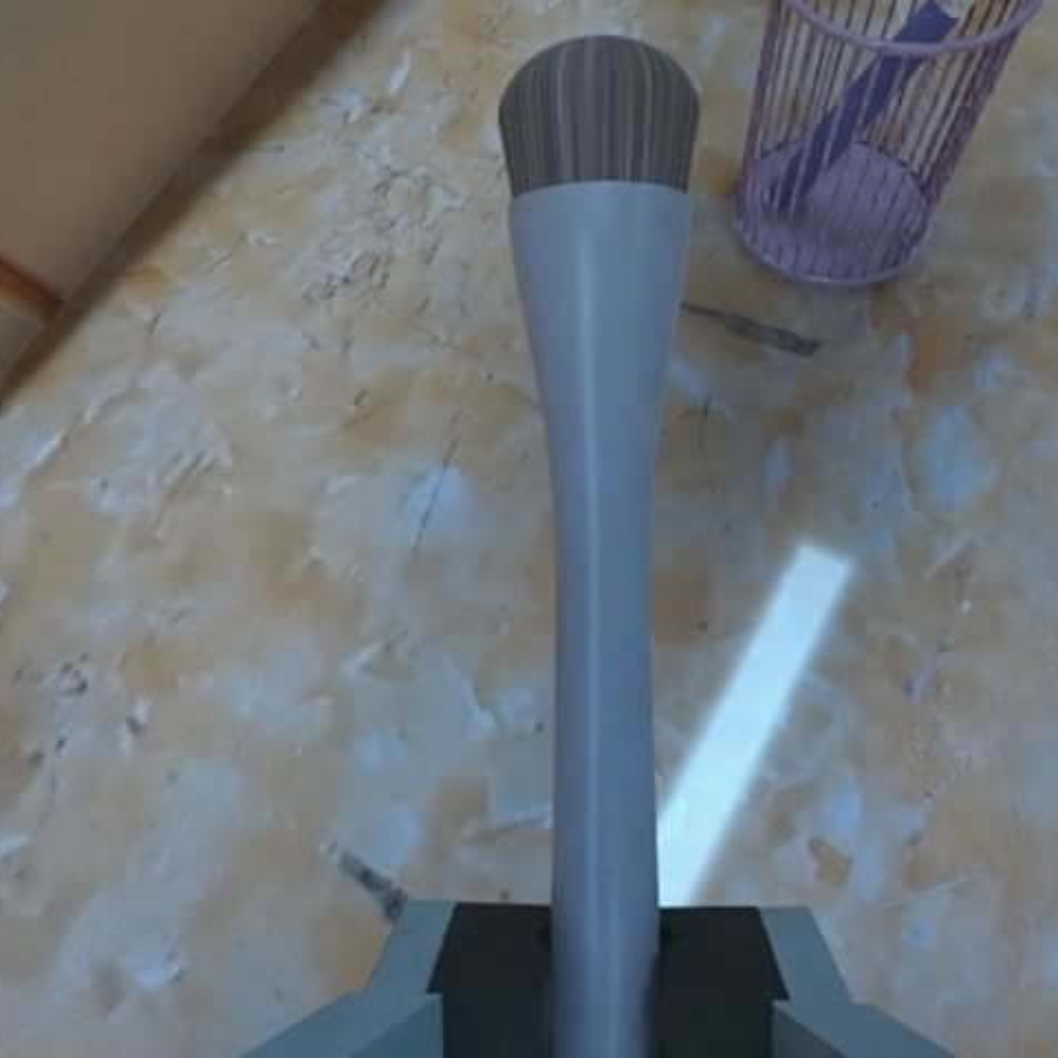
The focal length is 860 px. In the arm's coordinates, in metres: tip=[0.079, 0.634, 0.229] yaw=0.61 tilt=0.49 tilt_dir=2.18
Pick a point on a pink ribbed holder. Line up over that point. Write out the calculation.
Pink ribbed holder: at (849, 239)
Spot straight below the gripper: (607, 928)
Offset right in the picture ~ 0.096 m
Offset up in the picture ~ 0.242 m
Picture right, in the arm's axes = (cos(yaw), sin(yaw)) = (cos(0.61), sin(0.61)) = (0.820, 0.573)
Picture up, in the arm's axes = (-sin(yaw), cos(yaw)) = (-0.573, 0.820)
Move = offset right * picture right + offset up * picture up = 0.096 * (0.820, 0.573) + 0.242 * (-0.573, 0.820) = (-0.060, 0.253) m
Goal = tip + move = (0.079, 0.634) + (-0.060, 0.253) = (0.019, 0.887) m
Length of the move = sqrt((-0.060)**2 + 0.253**2) = 0.260 m
Lined up already (within 0.02 m)? 0.260 >= 0.02, so no
